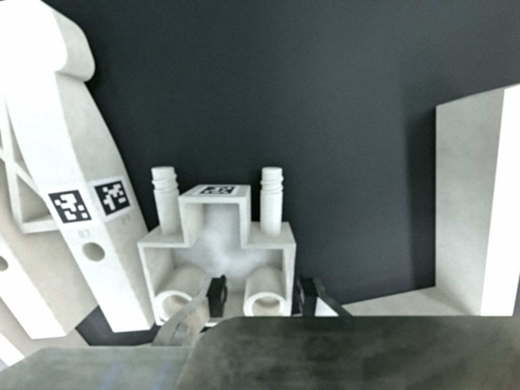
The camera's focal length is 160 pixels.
(1) After going 2cm forward, am I still short of the surface at (x=21, y=158)?
A: Yes
B: No
Solution: B: No
(2) is it lined up with the surface at (x=202, y=269) within 2cm or not
A: No
B: Yes
Solution: A: No
(3) What 3D move, in the hand's own frame, puts the fingertips on the surface at (x=398, y=235)?
A: left: 11.2cm; down: 2.6cm; forward: 2.3cm
B: right: 11.2cm; up: 2.6cm; forward: 2.3cm
C: left: 11.2cm; up: 2.6cm; forward: 2.3cm
D: right: 11.2cm; down: 2.6cm; forward: 2.3cm
Solution: B: right: 11.2cm; up: 2.6cm; forward: 2.3cm
(4) how much further does the gripper need to advance to be level with the surface at (x=202, y=269)
A: 7.3cm
B: 4.6cm
C: 3.0cm
D: 1.9cm
Solution: D: 1.9cm
(5) Can you confirm the surface at (x=21, y=158) lies to the right of the end effector?
A: No
B: Yes
Solution: A: No
